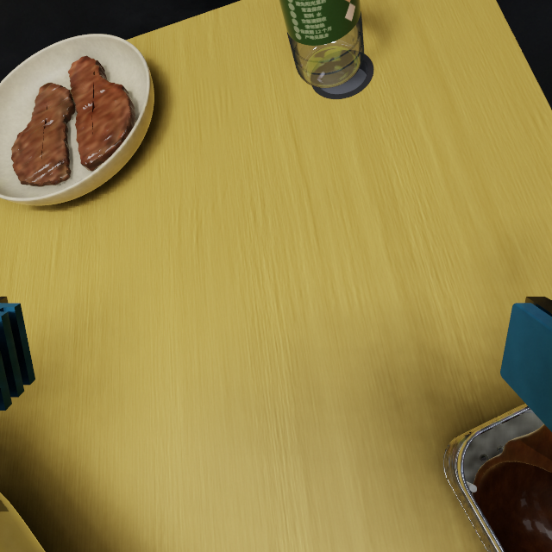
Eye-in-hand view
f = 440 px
Tell me how far into the scene point (x=193, y=21) sits, measured from the camera. In inches, please.
Answer:
19.6 inches
Point (x=72, y=143) closer than point (x=41, y=398)?
Answer:
no
I'd like the distance from the camera to point (x=341, y=371). In inches, please.
Answer:
12.4 inches
What's the as-the-crow-flies distance from point (x=72, y=143) to point (x=341, y=371)? In inches, please.
Answer:
14.4 inches
What's the camera-distance offset of point (x=151, y=377) beyond point (x=310, y=542)? In inches, please.
Answer:
2.7 inches
